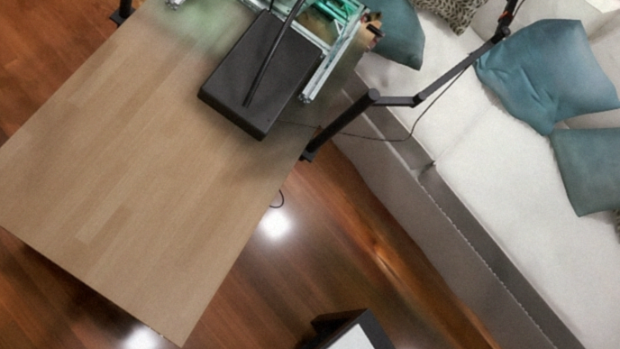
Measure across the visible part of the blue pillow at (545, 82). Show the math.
Actual size ≈ 38.8 cm
Opposite edges: (519, 29), (564, 119)
Size in pixels = sqrt((564 - 519)^2 + (119 - 29)^2) = 101 px
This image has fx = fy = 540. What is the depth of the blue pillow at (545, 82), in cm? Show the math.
Depth = focal length * actual size / size in pixels = 540 * 38.8 / 101 = 207.4 cm
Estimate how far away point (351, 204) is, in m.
2.339
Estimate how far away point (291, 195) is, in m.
2.266
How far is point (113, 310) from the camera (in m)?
1.890
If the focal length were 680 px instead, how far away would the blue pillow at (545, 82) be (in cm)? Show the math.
Depth = focal length * actual size / size in pixels = 680 * 38.8 / 101 = 261.2 cm
